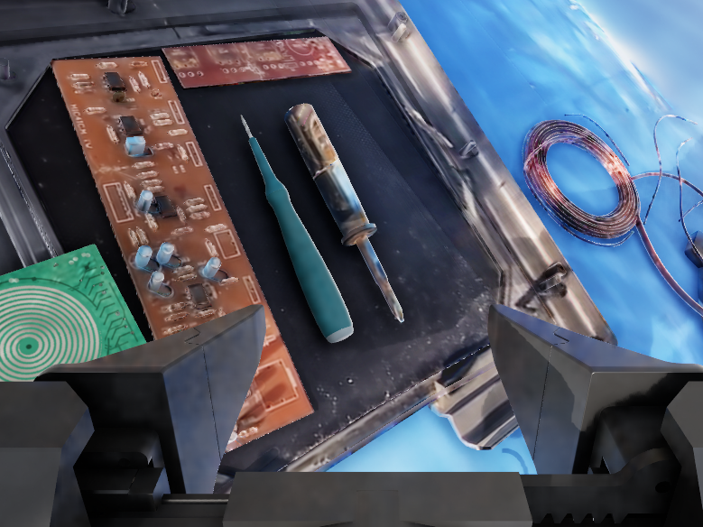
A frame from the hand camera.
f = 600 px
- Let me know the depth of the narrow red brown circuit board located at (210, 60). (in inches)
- 12.9 inches
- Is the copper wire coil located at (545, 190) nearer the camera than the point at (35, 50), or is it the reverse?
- the point at (35, 50)
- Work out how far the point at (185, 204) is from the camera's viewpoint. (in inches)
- 11.3 inches
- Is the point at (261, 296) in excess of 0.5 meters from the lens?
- nope
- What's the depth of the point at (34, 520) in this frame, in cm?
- 10.3 centimeters
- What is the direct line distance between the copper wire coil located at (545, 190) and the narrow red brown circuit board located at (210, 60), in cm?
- 23.5 centimeters
